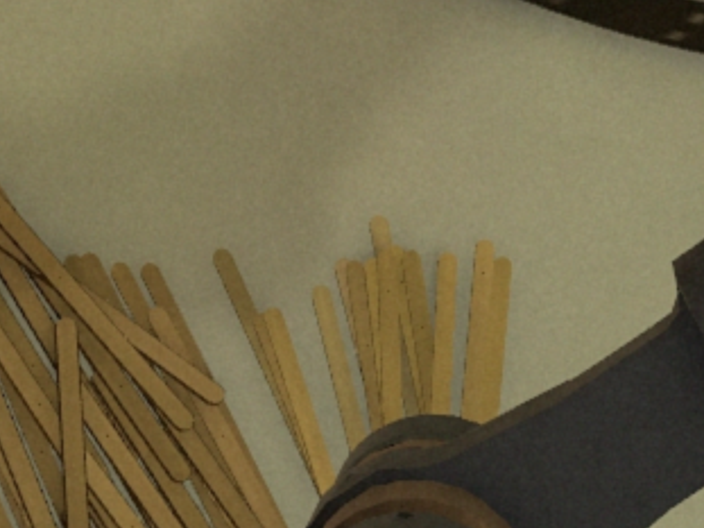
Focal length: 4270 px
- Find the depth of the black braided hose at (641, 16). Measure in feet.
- around 4.3 feet
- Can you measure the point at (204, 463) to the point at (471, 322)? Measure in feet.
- around 0.3 feet
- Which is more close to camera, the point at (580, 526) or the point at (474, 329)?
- the point at (580, 526)
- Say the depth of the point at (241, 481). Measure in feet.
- around 4.1 feet
